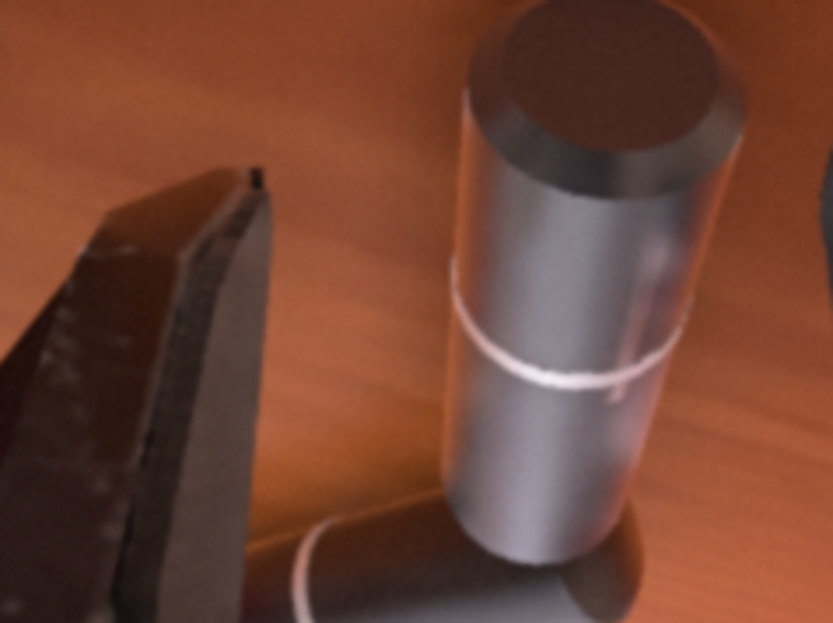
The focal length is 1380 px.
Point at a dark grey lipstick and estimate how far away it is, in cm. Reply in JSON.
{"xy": [568, 218], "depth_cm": 9.9}
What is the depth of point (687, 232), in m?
0.104
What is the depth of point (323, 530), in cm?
18.8
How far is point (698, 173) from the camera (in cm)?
9.8
